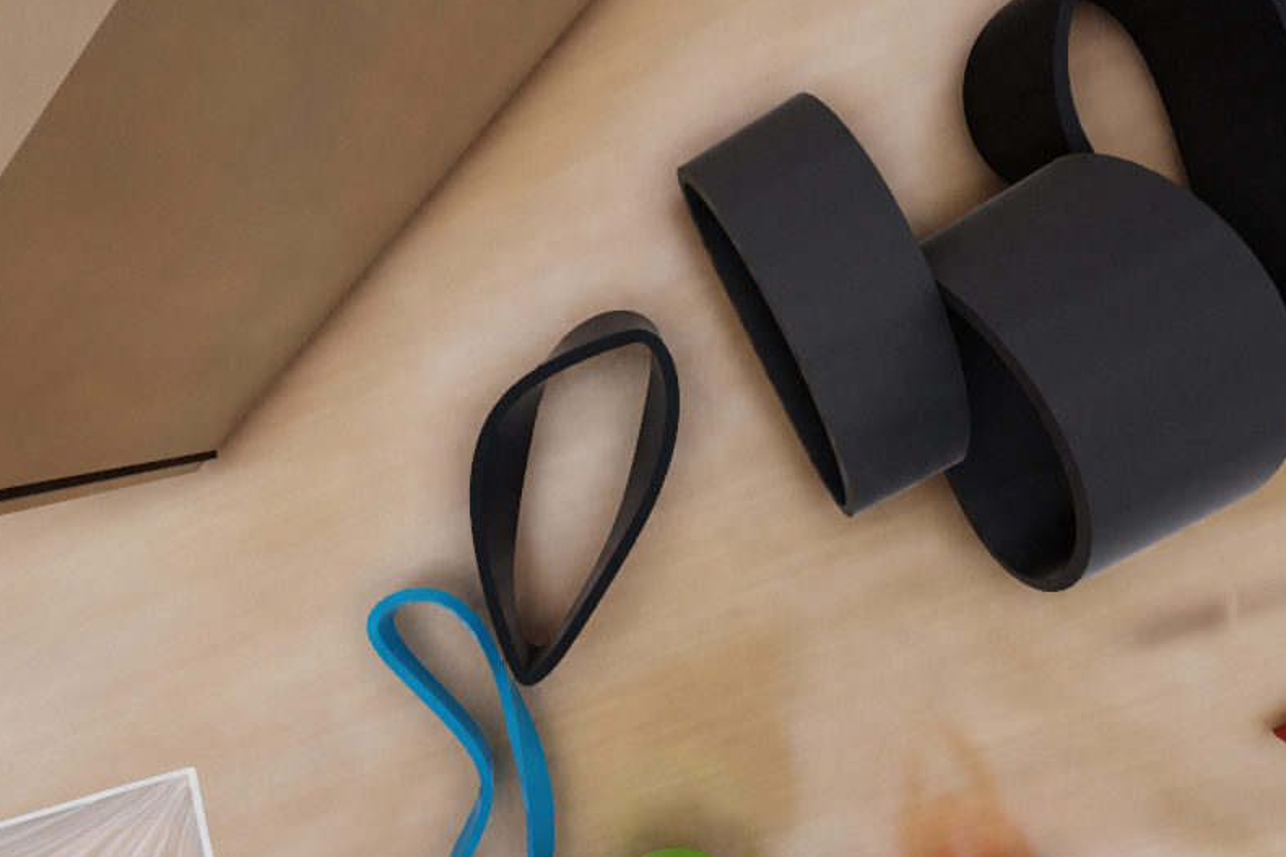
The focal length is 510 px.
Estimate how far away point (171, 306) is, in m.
0.049
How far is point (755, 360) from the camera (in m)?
0.075
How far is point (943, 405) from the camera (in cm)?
6.0
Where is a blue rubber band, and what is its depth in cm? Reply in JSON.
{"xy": [464, 729], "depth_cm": 8.3}
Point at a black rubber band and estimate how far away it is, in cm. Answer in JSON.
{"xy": [771, 191], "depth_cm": 5.6}
